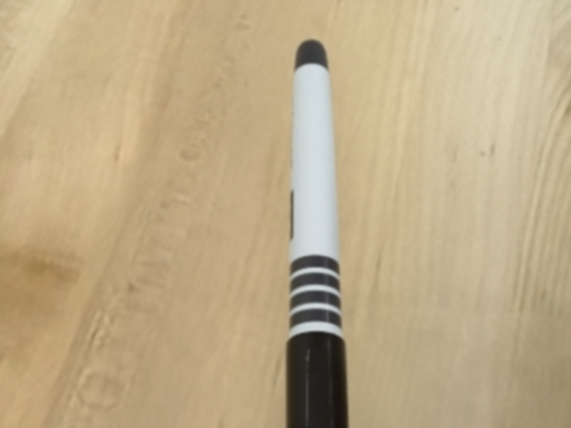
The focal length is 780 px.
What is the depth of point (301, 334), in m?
0.156
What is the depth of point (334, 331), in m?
0.157
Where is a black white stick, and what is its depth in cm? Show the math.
Pixel: (312, 104)
Edge pixels: (290, 188), (336, 188)
Apparent span = 336 - 290 = 46 px
Actual span: about 1.0 cm
Distance from the camera = focal length * actual span / apparent span = 780 * 1.0 / 46 = 17.0 cm
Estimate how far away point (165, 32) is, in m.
0.279
